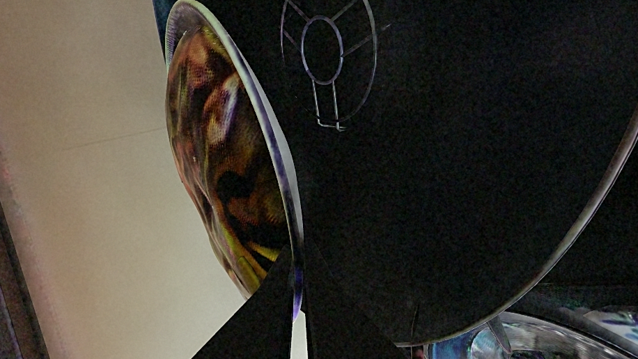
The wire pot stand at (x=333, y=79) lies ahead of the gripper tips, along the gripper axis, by 19.1 centimetres.
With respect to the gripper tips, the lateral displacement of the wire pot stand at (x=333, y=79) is 3.0 centimetres to the right.
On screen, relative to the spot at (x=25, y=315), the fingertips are higher.
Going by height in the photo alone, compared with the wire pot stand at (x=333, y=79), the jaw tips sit lower.
